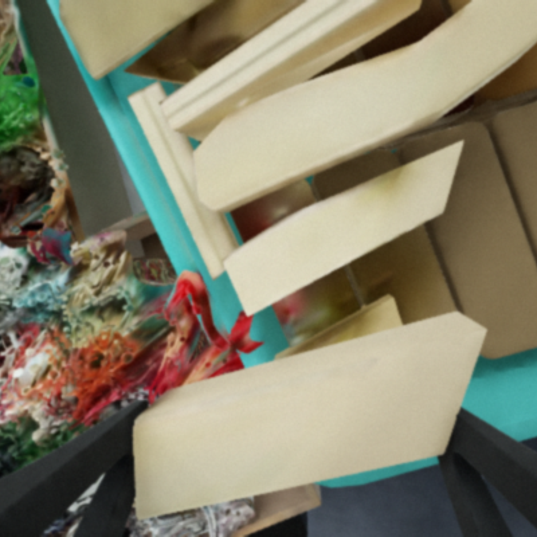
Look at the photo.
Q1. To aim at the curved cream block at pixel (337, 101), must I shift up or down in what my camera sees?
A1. Up

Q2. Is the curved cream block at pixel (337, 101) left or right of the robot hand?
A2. Right

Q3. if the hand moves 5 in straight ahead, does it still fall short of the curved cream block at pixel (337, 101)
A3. No

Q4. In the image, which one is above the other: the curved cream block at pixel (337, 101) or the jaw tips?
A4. The curved cream block at pixel (337, 101)

